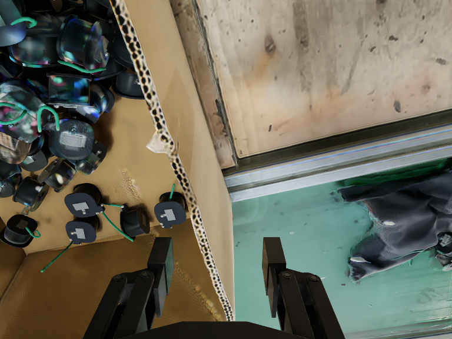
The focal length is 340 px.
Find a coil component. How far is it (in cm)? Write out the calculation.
Location: (93, 50)
Edges: (58, 35), (110, 49)
Apparent size = √((110 − 58)² + (49 − 35)²) = 54 px
Physical size ≈ 3.8 cm
Depth = focal length × physical size ÷ apparent size = 340 × 3.8 ÷ 54 = 23.9 cm
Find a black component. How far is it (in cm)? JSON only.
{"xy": [82, 228], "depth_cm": 40.4}
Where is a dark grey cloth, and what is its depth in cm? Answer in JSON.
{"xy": [386, 245], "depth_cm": 46.7}
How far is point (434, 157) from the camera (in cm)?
39.0
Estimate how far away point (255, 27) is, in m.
0.325
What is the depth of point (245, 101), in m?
0.370
